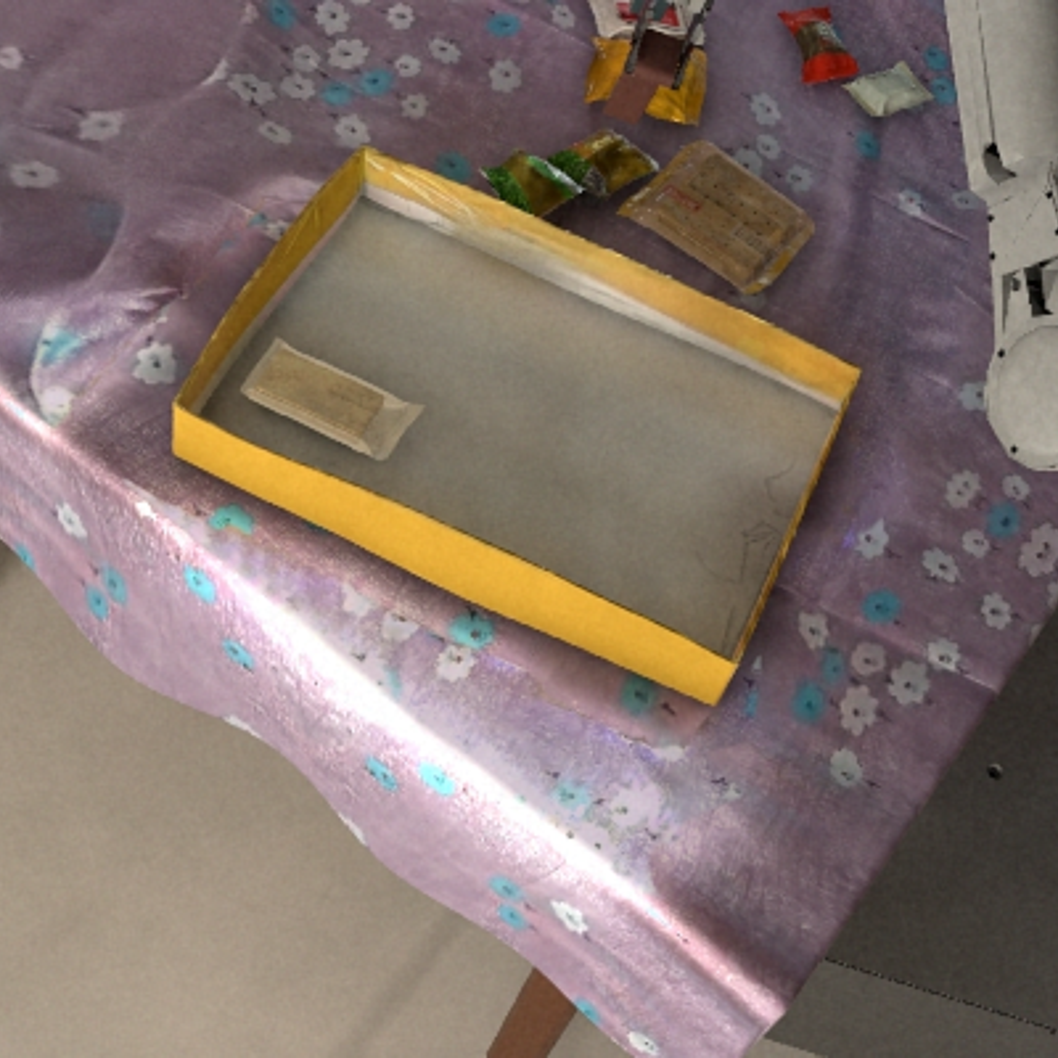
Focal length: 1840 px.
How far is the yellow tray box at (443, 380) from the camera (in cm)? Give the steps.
Physical size ≈ 33.1 cm
Edge pixels: (242, 290), (793, 539)
Apparent size = √((793 − 242)² + (539 − 290)²) = 605 px
Distance = focal length × physical size / apparent size = 1840 × 33.1 / 605 = 100.7 cm
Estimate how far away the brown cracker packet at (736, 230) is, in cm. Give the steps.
Physical size ≈ 10.0 cm
Edge pixels: (659, 174), (785, 265)
Apparent size = √((785 − 659)² + (265 − 174)²) = 155 px
Distance = focal length × physical size / apparent size = 1840 × 10.0 / 155 = 118.7 cm
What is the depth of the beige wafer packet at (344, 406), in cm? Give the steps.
Physical size ≈ 8.9 cm
Edge pixels: (255, 365), (402, 433)
Apparent size = √((402 − 255)² + (433 − 365)²) = 162 px
Distance = focal length × physical size / apparent size = 1840 × 8.9 / 162 = 101.1 cm
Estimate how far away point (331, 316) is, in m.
1.038
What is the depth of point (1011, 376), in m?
0.750
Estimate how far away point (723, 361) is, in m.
1.068
